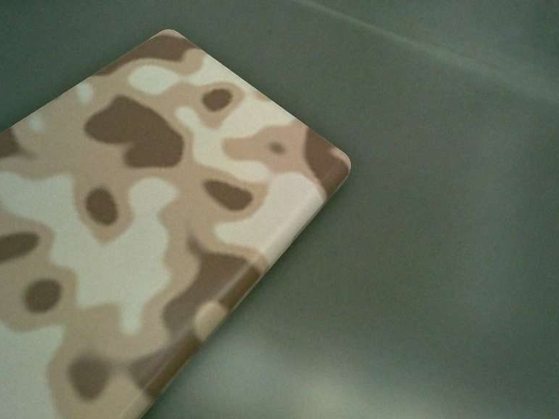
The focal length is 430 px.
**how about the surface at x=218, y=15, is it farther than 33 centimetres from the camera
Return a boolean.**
False

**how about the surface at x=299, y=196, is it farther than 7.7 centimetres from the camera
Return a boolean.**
True

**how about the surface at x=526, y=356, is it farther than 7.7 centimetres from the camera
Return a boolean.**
True

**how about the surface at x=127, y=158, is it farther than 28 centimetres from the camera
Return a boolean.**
False

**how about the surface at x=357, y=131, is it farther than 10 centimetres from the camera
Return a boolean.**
True

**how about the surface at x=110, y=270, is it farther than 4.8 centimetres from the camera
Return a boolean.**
True

